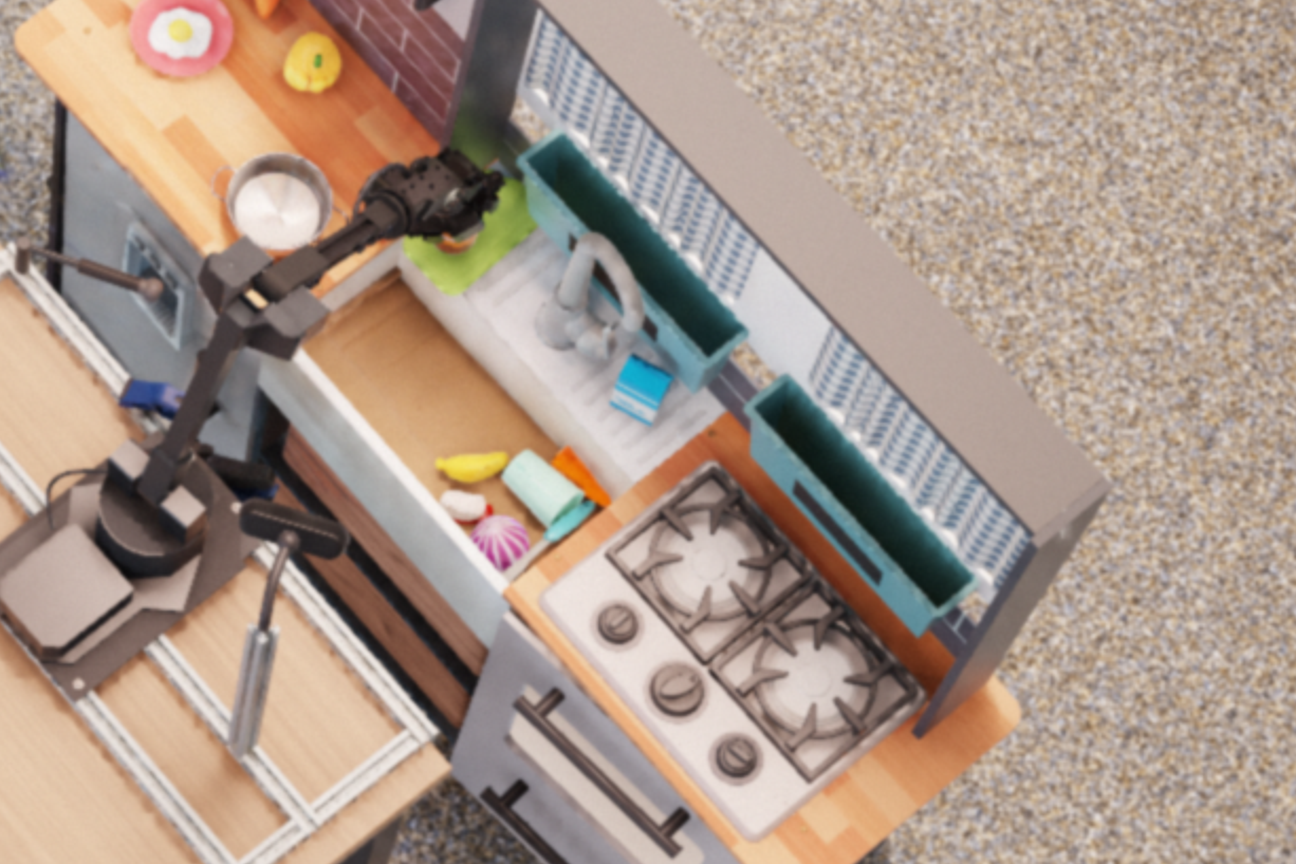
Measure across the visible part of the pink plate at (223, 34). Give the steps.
True size: about 9.6 cm
Edges: (129, 29), (232, 29)
Size in pixels = 232 - 129 = 103 px
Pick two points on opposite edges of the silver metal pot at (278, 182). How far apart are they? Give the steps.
True size: about 9.8 cm
Edges: (232, 225), (323, 175)
Size in pixels = sqrt((323 - 232)^2 + (225 - 175)^2) = 104 px
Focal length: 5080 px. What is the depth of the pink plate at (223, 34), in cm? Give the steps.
Depth = focal length * true size / size in pixels = 5080 * 9.6 / 103 = 473.5 cm
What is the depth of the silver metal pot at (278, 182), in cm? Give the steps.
Depth = focal length * true size / size in pixels = 5080 * 9.8 / 104 = 478.7 cm
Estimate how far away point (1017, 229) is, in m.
5.304
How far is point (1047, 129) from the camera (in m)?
5.350
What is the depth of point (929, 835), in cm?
504.3
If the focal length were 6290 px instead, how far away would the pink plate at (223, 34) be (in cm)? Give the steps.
Depth = focal length * true size / size in pixels = 6290 * 9.6 / 103 = 586.3 cm
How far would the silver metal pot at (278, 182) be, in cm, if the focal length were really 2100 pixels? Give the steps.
Depth = focal length * true size / size in pixels = 2100 * 9.8 / 104 = 197.9 cm
